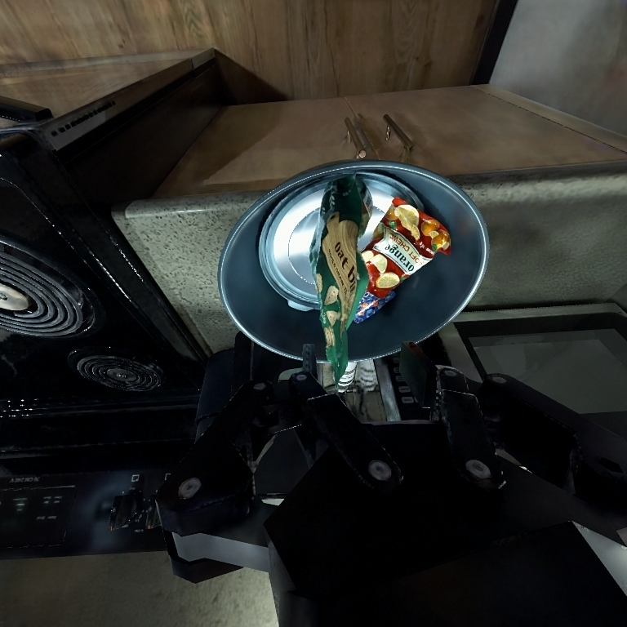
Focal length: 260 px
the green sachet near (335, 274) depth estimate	22.9 cm
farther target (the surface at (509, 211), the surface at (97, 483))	the surface at (97, 483)
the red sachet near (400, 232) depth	32.4 cm
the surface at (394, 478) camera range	6.5 cm
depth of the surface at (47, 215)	28.2 cm
